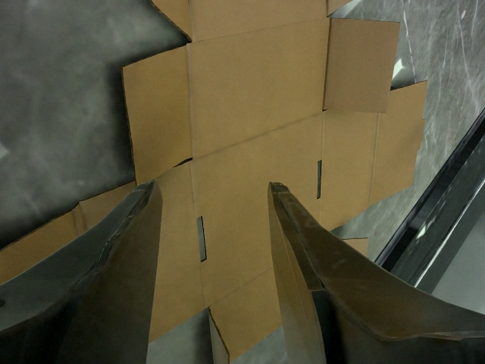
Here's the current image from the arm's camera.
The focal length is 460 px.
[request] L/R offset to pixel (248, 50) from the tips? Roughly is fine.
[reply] Right by 0.02 m
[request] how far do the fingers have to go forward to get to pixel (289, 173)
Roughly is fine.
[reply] 0.09 m
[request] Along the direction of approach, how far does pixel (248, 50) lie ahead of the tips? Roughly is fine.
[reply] 0.11 m
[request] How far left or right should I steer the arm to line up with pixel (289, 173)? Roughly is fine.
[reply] Right by 0.04 m
